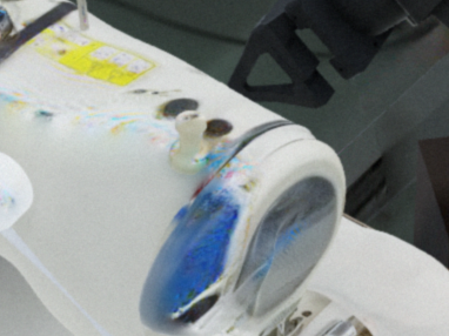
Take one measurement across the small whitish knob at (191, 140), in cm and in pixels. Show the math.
True size ≈ 3.4 cm
Edge pixels: (185, 174), (198, 111)
Apparent size = √((198 - 185)² + (174 - 111)²) = 64 px
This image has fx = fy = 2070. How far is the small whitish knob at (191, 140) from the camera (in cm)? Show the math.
Depth = focal length × true size / apparent size = 2070 × 3.4 / 64 = 110.0 cm
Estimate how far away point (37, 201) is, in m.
1.139
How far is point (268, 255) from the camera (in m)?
1.112
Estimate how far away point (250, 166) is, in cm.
108.7
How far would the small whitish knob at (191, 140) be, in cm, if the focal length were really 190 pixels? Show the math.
Depth = focal length × true size / apparent size = 190 × 3.4 / 64 = 10.1 cm
